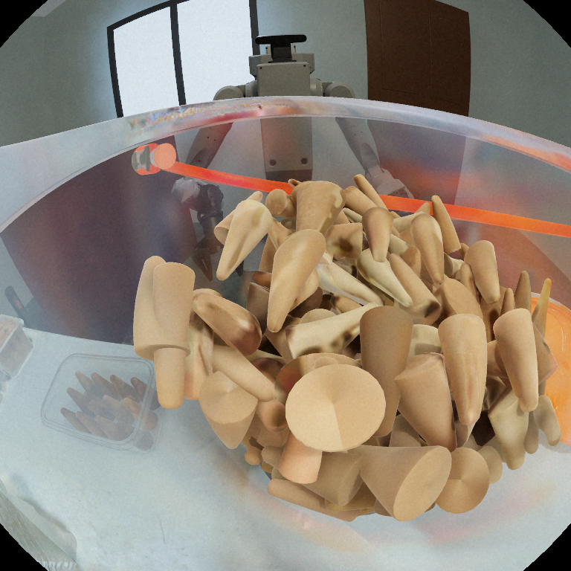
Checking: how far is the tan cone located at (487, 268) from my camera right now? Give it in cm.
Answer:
It's 9.3 centimeters away.
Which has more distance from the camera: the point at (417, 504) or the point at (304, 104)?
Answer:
It would be the point at (304, 104).
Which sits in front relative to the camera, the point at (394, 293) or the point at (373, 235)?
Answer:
The closer one is the point at (394, 293).
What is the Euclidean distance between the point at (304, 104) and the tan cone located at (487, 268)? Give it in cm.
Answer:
About 13.1 centimeters apart.
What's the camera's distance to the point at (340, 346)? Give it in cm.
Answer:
Somewhere near 8.9 centimeters.
